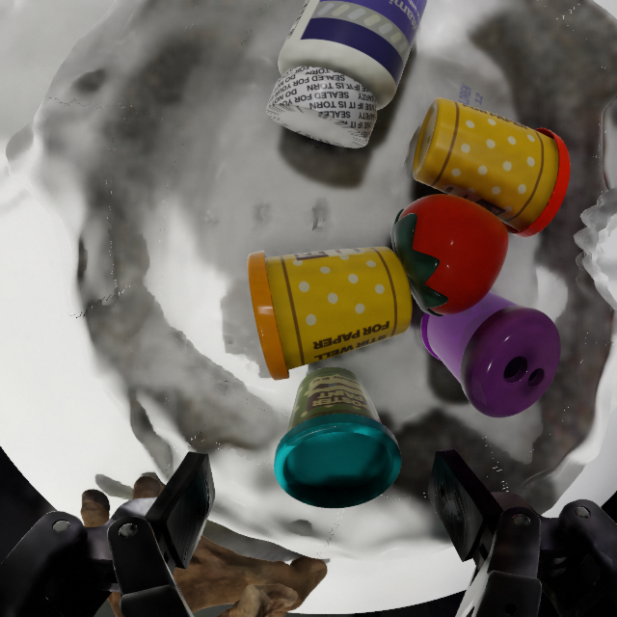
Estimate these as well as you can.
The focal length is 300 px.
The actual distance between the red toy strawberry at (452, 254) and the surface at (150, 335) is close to 0.13 m.
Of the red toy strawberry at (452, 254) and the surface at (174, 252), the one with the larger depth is the surface at (174, 252).
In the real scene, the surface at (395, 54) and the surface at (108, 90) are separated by 0.10 m, point to point.
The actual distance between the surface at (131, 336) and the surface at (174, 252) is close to 0.04 m.
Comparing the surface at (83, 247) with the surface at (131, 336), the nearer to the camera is the surface at (83, 247).
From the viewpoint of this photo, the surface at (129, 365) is 0.11 m away.
